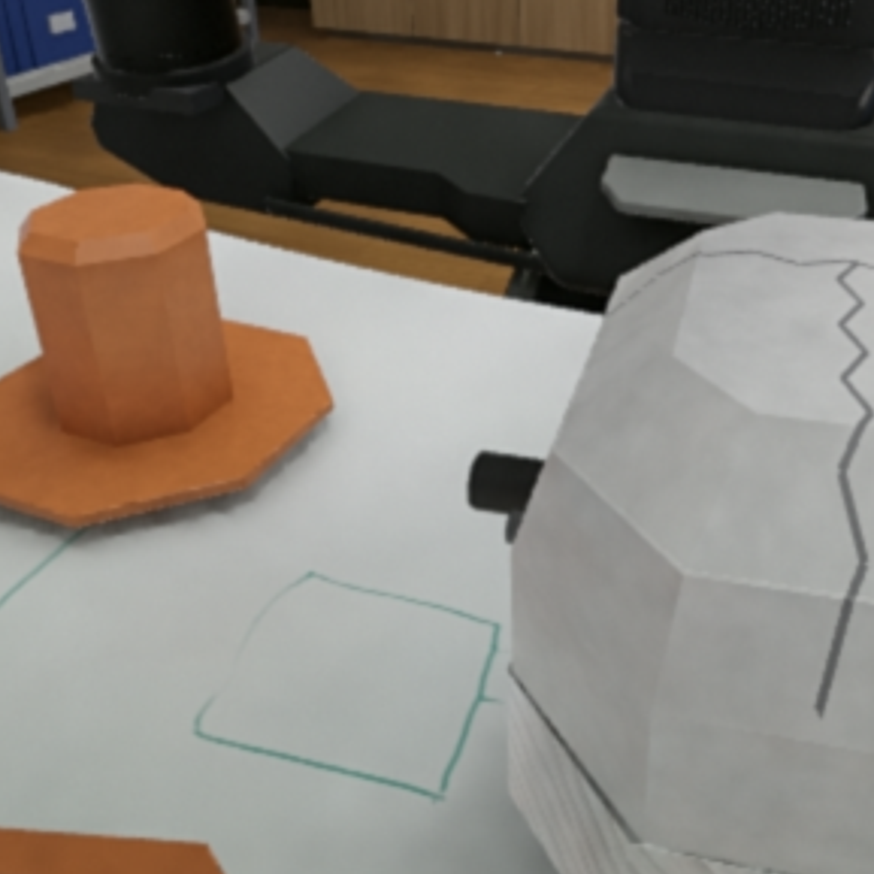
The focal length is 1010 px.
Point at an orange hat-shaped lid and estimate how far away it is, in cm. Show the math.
Pixel: (131, 276)
Edge pixels: (109, 520), (206, 230)
Size in the image = sqrt((206 - 109)**2 + (520 - 230)**2) = 306 px
Physical size ~ 8.2 cm
Distance = focal length * physical size / size in the image = 1010 * 8.2 / 306 = 27.1 cm
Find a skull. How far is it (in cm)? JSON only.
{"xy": [609, 851], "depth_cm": 12.7}
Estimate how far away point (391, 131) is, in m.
0.604
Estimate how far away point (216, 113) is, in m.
0.589
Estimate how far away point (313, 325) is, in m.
0.375
